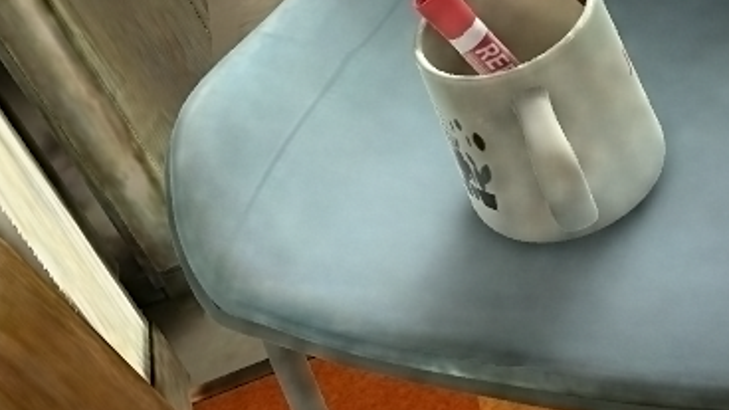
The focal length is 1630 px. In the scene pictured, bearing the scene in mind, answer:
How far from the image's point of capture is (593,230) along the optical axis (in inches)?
30.53

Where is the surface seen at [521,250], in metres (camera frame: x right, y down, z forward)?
(0.075, 0.022, 0.789)

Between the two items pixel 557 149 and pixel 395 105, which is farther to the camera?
pixel 395 105

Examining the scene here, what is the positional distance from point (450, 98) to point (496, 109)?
0.074ft

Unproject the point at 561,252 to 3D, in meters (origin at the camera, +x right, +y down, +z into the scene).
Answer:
(0.092, 0.022, 0.777)

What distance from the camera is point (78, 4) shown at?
163.6cm

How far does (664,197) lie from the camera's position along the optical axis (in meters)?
0.776

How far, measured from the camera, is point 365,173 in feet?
2.836

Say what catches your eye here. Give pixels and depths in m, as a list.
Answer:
- white mug [571,171]: 0.699 m

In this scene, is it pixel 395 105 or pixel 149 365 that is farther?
pixel 149 365

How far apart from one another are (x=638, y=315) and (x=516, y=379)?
0.062 m

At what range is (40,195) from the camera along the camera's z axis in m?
1.536

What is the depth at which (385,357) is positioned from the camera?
79.3cm

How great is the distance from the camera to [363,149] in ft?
2.874

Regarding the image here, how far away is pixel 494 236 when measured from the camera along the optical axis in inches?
31.63

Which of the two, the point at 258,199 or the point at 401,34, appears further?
the point at 401,34

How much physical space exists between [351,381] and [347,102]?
797 mm

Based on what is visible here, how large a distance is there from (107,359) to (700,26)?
807mm
